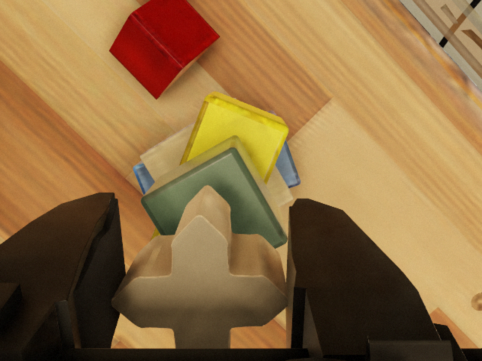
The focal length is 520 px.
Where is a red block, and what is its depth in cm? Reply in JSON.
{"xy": [152, 43], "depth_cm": 20.3}
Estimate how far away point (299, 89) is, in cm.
22.5
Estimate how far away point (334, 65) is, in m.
0.22
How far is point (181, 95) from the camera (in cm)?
22.6
